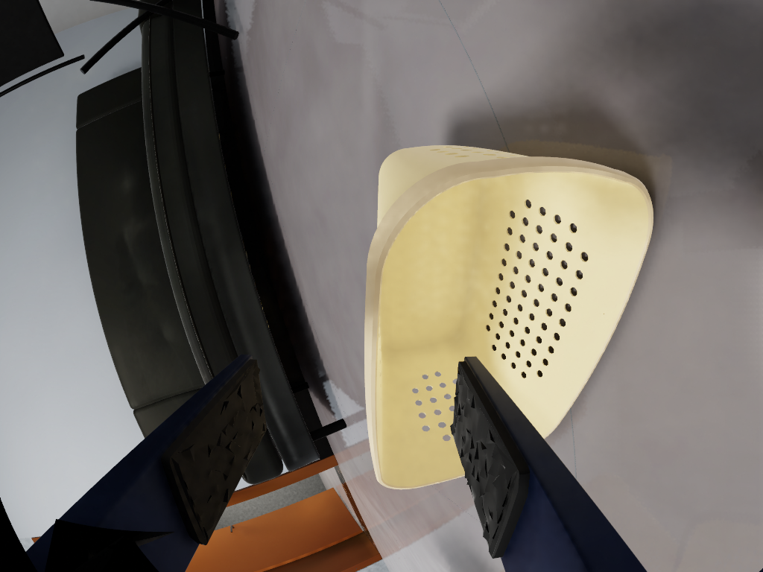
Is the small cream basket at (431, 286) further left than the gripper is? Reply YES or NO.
NO
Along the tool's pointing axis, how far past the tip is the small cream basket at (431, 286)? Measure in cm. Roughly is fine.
roughly 17 centimeters
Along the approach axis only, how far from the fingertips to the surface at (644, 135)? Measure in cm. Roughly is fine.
roughly 4 centimeters
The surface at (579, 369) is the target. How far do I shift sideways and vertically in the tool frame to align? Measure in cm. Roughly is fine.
13 centimeters to the right, 4 centimeters down
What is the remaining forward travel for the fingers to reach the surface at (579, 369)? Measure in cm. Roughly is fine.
roughly 9 centimeters
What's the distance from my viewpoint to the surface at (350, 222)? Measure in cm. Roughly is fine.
roughly 48 centimeters
